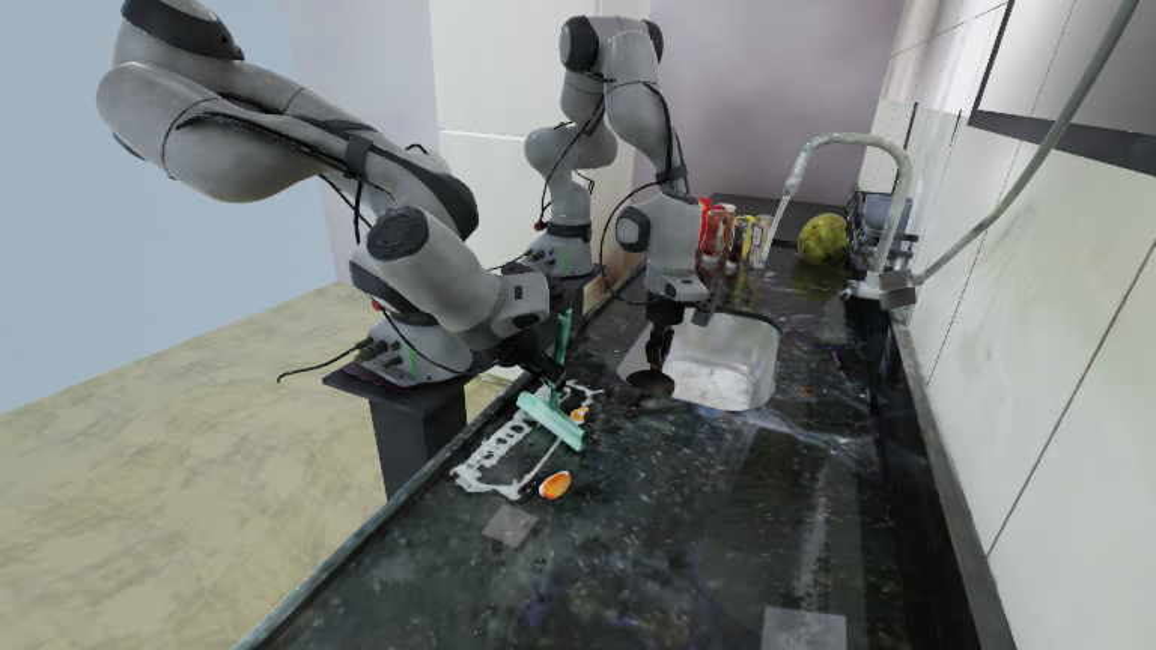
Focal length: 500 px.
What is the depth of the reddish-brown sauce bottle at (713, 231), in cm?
152.1
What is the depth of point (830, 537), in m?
0.626
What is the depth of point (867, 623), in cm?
52.6
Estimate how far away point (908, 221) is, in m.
0.975
